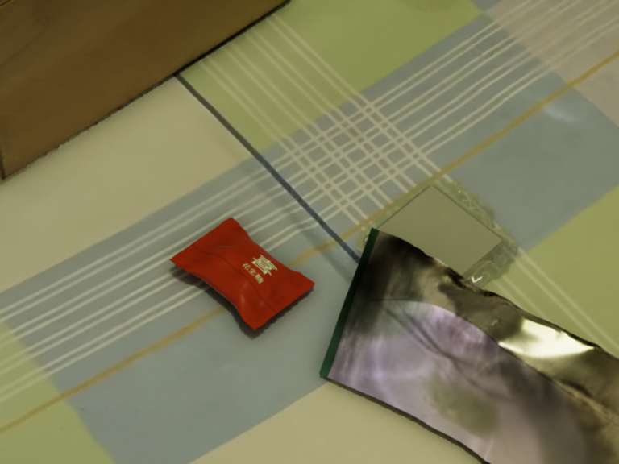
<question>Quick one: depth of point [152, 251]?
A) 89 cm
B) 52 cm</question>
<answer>A</answer>
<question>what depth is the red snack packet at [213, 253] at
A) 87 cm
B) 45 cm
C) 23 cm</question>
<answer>A</answer>
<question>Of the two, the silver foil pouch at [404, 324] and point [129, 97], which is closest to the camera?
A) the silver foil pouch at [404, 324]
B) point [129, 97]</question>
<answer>A</answer>
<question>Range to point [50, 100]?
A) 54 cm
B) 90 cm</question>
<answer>B</answer>
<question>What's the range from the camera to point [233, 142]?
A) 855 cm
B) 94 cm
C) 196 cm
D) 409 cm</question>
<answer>B</answer>
